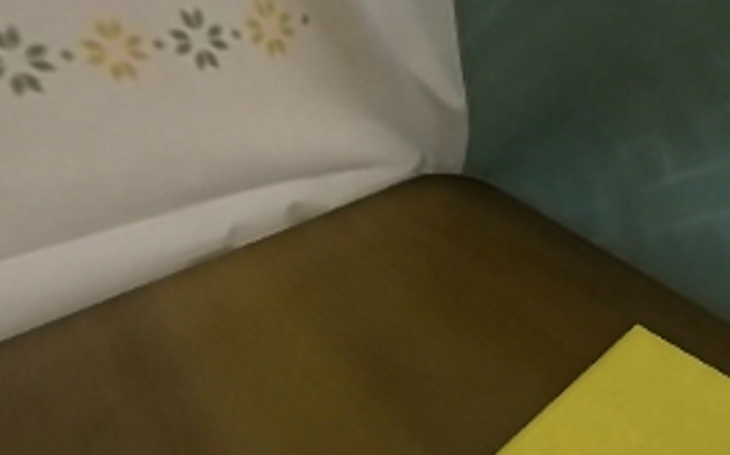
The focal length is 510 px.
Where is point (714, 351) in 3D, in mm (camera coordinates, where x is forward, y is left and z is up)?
(218, -172, -61)

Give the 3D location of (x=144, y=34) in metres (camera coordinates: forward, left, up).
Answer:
(0.287, 0.103, 0.093)

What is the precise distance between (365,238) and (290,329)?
0.085 m

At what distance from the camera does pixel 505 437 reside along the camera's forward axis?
0.198 metres

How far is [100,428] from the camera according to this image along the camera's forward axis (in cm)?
23.1

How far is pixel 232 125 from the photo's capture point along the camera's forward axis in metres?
0.315

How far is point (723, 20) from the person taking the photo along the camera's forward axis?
19.4 cm

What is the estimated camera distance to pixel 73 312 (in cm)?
29.9

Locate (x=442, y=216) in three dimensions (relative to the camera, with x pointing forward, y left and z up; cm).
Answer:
(33.9, -5.9, 0.4)

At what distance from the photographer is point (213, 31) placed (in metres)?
0.301

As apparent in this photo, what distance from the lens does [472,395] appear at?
21.7cm

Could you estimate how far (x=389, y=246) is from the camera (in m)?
0.317

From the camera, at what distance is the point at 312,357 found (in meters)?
0.249
